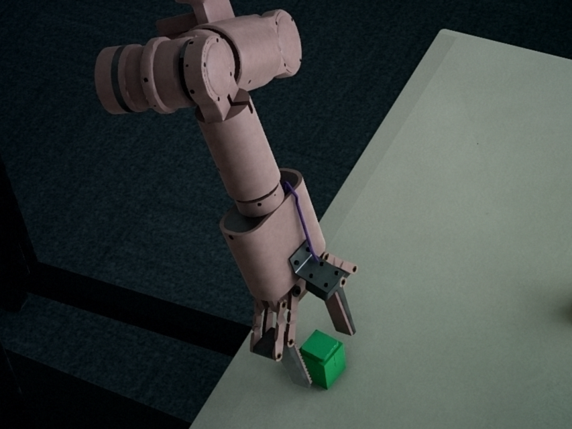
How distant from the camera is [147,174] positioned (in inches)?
107.66

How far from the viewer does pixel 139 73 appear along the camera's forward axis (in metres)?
1.185

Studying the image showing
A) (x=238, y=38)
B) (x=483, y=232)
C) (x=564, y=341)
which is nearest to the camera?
(x=238, y=38)

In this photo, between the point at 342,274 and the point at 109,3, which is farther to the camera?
the point at 109,3

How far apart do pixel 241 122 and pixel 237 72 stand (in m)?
0.094

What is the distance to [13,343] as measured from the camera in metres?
2.496

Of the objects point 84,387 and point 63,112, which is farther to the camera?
point 63,112

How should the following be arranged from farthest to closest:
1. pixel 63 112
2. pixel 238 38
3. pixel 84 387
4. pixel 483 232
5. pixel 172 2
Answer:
pixel 172 2, pixel 63 112, pixel 84 387, pixel 483 232, pixel 238 38

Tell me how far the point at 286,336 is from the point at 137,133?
154.6 centimetres

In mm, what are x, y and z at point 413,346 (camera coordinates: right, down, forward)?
(123, 128, 1425)

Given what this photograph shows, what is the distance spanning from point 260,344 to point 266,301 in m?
0.040

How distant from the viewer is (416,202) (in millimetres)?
1552

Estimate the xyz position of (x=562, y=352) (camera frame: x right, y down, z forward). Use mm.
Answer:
(264, 132, 1403)

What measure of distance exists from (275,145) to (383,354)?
1.359 metres

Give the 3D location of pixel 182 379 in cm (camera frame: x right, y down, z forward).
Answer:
(-17.0, 27.0, 241.0)

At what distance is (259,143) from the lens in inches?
48.08

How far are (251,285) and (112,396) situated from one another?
76.6cm

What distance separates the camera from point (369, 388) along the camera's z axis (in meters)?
1.398

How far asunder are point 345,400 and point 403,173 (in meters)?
0.299

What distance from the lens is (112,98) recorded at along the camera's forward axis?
120.1cm

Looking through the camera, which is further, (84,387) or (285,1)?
(285,1)

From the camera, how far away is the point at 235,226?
1256 millimetres

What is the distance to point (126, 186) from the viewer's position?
271.9cm
